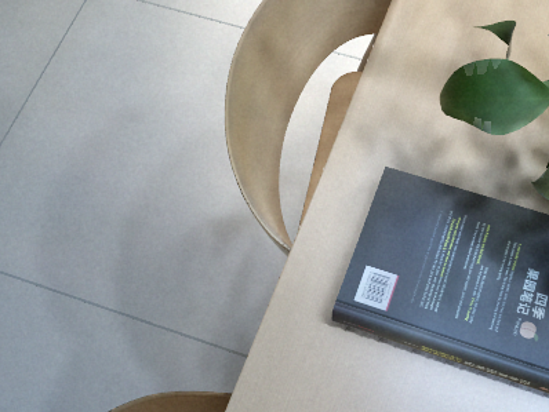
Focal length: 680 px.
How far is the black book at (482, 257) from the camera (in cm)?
72.1
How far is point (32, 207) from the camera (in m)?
1.607
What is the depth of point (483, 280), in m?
0.686
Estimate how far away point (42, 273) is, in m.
1.546
